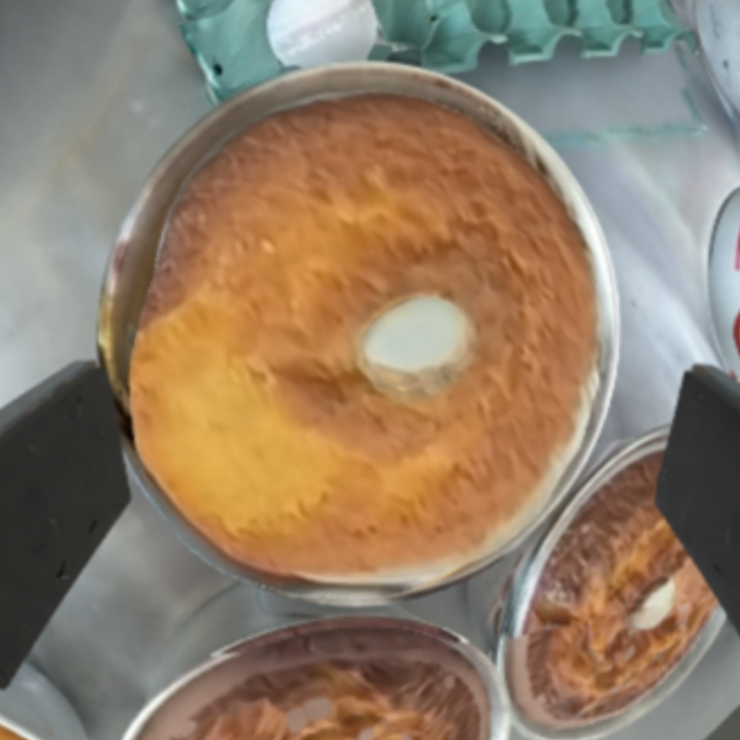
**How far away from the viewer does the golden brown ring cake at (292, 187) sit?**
169 mm

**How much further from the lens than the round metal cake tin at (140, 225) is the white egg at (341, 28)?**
24 mm

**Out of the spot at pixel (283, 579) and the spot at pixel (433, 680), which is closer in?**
The spot at pixel (283, 579)

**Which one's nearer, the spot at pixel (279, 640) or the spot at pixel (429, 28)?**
The spot at pixel (279, 640)

